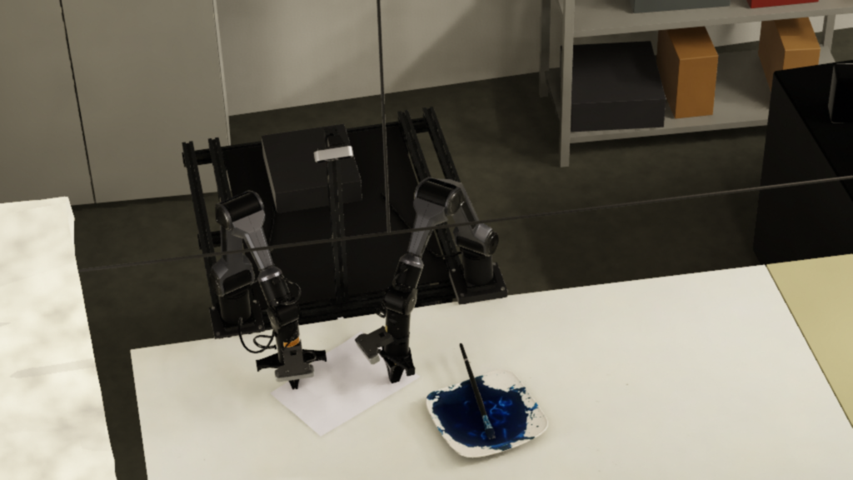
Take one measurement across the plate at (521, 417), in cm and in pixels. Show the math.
Physical size ≈ 24.1 cm
Edges: (439, 431), (533, 399)
Apparent size = √((533 - 439)² + (431 - 399)²) = 99 px
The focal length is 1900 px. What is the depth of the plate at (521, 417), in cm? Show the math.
Distance from the camera = focal length × physical size / apparent size = 1900 × 24.1 / 99 = 462.5 cm
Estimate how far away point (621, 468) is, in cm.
428.5
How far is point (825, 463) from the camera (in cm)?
428.3
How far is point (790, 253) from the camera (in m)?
5.570
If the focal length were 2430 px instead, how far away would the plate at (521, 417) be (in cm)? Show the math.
Distance from the camera = focal length × physical size / apparent size = 2430 × 24.1 / 99 = 591.5 cm
